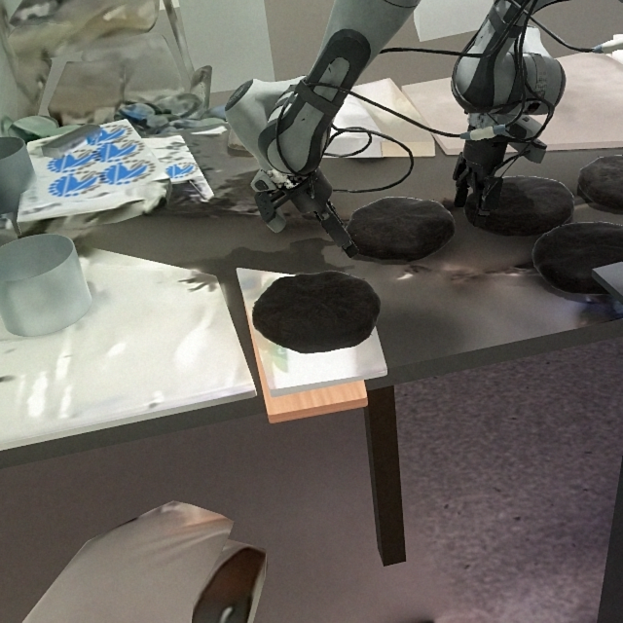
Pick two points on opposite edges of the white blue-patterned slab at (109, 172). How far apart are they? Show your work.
Physical size ~ 32.4 cm
Opposite edges: (20, 194), (159, 161)
Size in pixels = sqrt((159 - 20)**2 + (194 - 161)**2) = 143 px
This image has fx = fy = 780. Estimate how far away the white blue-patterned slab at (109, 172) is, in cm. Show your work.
Distance = focal length * physical size / size in pixels = 780 * 32.4 / 143 = 176.7 cm
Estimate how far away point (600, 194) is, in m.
1.493
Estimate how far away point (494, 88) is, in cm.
121.8
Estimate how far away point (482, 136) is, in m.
1.076
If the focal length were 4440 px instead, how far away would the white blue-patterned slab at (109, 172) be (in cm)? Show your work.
Distance = focal length * physical size / size in pixels = 4440 * 32.4 / 143 = 1006.0 cm
